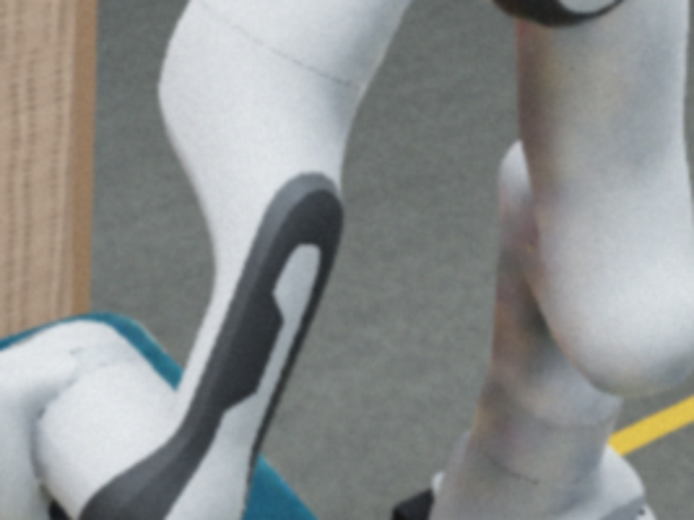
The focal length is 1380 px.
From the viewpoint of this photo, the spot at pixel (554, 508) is one hundred thirteen centimetres away.
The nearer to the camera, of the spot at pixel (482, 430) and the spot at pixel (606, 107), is the spot at pixel (606, 107).
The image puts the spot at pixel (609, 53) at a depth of eighty-six centimetres.
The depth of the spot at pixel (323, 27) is seventy-three centimetres.
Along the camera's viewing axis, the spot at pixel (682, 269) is ninety-four centimetres out.
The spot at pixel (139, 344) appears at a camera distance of one hundred forty-one centimetres.
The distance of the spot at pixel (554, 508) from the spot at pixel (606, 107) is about thirty-eight centimetres.
